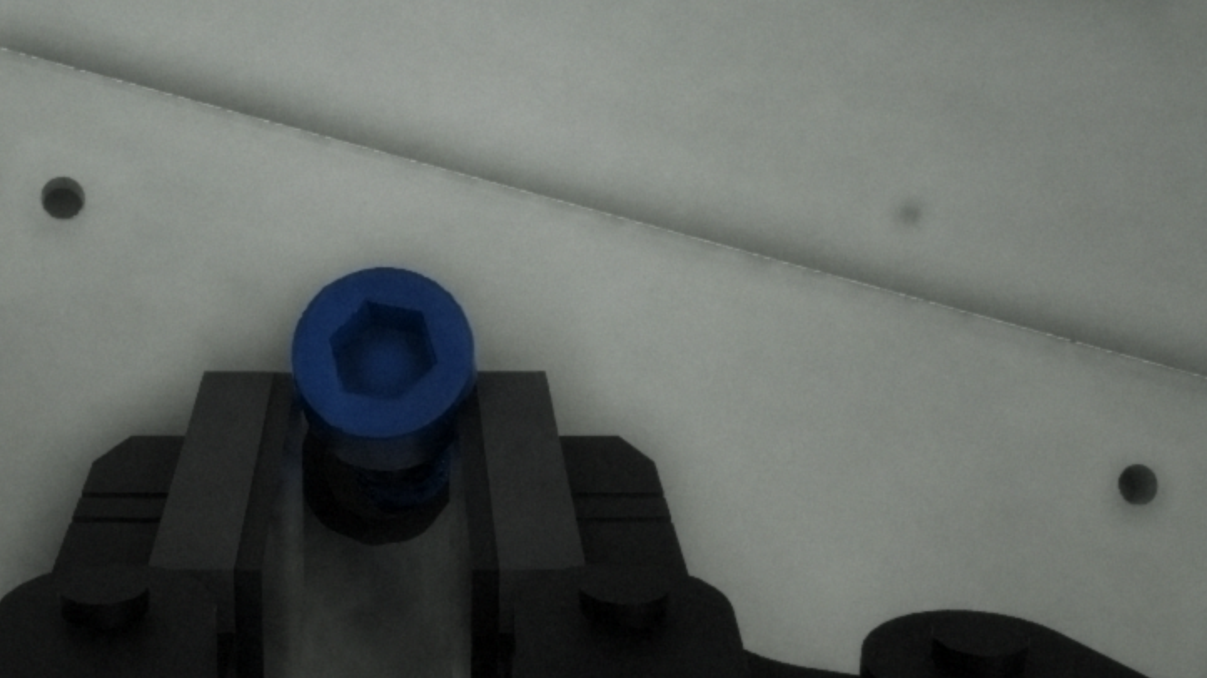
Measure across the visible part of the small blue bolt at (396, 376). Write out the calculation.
True size ≈ 1.4 cm
Edges: (318, 439), (468, 319)
Size in the image = sqrt((468 - 318)^2 + (439 - 319)^2) = 192 px
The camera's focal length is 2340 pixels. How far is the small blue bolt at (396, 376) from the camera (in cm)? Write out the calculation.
Depth = focal length * true size / size in the image = 2340 * 1.4 / 192 = 17.1 cm
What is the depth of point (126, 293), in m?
0.182
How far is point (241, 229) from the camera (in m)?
0.184
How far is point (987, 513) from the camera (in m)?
0.190
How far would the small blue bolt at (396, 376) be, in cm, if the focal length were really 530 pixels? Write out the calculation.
Depth = focal length * true size / size in the image = 530 * 1.4 / 192 = 3.9 cm
